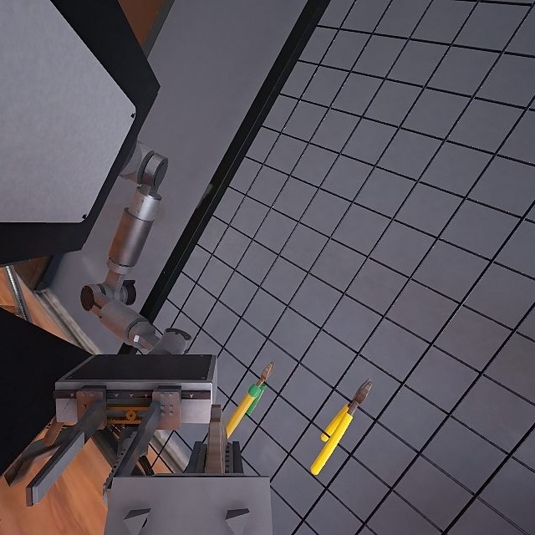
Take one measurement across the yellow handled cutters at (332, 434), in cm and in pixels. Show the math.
Actual size ≈ 15.7 cm
Edges: (311, 470), (365, 381)
Size in pixels = sqrt((365 - 311)^2 + (470 - 381)^2) = 104 px
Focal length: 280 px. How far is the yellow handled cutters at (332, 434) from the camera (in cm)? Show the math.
Distance from the camera = focal length * actual size / size in pixels = 280 * 15.7 / 104 = 42.3 cm
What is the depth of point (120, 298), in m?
0.672
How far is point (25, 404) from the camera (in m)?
0.354
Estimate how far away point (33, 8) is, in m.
0.149
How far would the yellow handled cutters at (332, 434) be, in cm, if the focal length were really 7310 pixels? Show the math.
Distance from the camera = focal length * actual size / size in pixels = 7310 * 15.7 / 104 = 1103.5 cm
